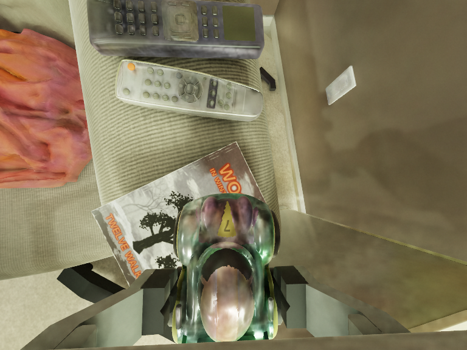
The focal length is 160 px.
(1) Which way and how far, horizontally and vertically, to line the fingers up with the grey remote control seen at (205, 88) in cm?
Solution: Left: 2.4 centimetres; up: 15.9 centimetres
(2) Determine the axial distance between the fingertips and the grey remote control seen at (205, 88). Use cm.
Solution: 9.3 centimetres
